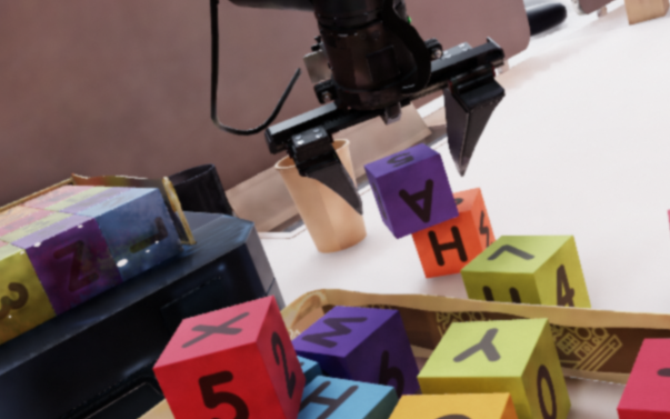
**Question:** What's the camera's distance to the purple block at (407, 190) (millimeters)?
**Answer:** 535

**Question:** Along the viewing direction, how far away is pixel (639, 339) (millimeters)?
**Answer:** 351

**Question:** Pixel (85, 325) nearer to the lens than the red block at (251, 385)?
**Answer:** No

**Question:** Which is nearer in depth, pixel (656, 281) or pixel (577, 53)?
**Answer:** pixel (656, 281)

**Question:** How far is the red block at (251, 385) located from pixel (577, 53) (millimeters)?
**Answer:** 1119

**Question:** From the camera, how far is pixel (39, 15) (millimeters)?
**Answer:** 763

**Question:** How far back from pixel (573, 292) is pixel (148, 1) along the optical axis (millimeters)?
**Answer:** 411

